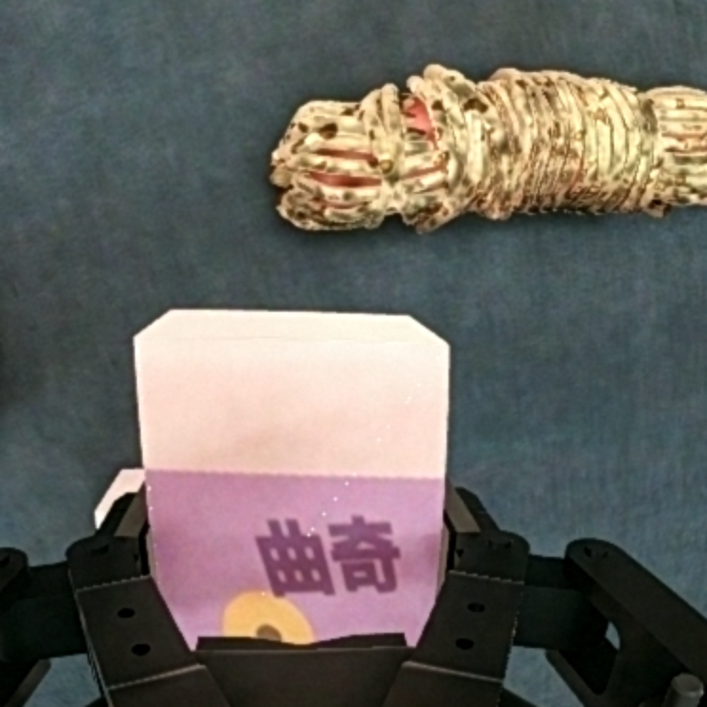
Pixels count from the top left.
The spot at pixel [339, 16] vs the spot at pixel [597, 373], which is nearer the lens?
the spot at pixel [339, 16]

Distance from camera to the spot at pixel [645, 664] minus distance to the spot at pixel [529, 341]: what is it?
-155 mm

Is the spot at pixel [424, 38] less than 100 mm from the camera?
nope

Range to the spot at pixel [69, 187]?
207 mm

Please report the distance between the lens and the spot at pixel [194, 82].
205 mm

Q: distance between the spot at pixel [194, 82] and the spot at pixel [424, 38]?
84 mm

